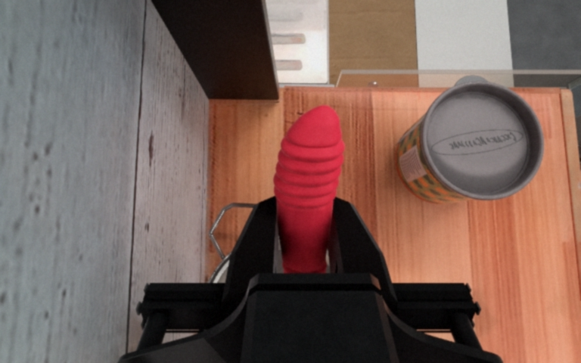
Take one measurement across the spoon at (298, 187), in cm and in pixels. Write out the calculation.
Actual size ≈ 2.2 cm
Opposite edges: (273, 183), (335, 193)
Size in pixels = √((335 − 273)² + (193 − 183)²) = 63 px
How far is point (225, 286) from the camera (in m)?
0.109
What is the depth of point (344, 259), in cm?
11.7
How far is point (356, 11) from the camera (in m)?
0.404
